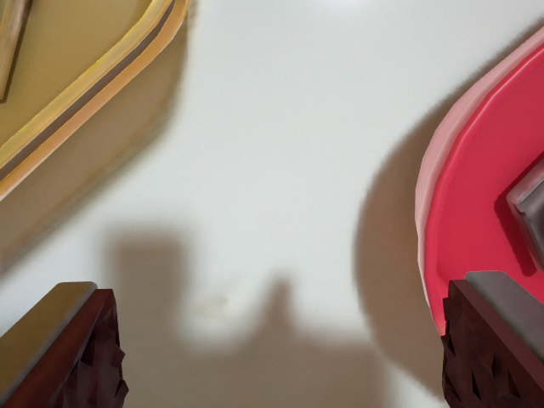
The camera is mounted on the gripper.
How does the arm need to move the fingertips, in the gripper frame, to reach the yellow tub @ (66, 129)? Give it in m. 0.051 m to the left, 0.020 m up and 0.066 m forward in the gripper frame.
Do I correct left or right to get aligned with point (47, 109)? Confirmed: left.
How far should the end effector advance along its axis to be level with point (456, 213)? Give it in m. 0.131 m forward.
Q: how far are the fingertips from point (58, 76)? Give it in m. It measures 0.129 m.
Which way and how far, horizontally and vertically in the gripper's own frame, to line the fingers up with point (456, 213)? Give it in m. The alignment correction needed for point (456, 213) in the gripper's frame is 0.067 m to the right and 0.018 m down.
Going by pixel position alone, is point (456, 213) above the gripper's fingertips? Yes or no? Yes.
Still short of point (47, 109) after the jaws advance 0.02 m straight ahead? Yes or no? Yes.
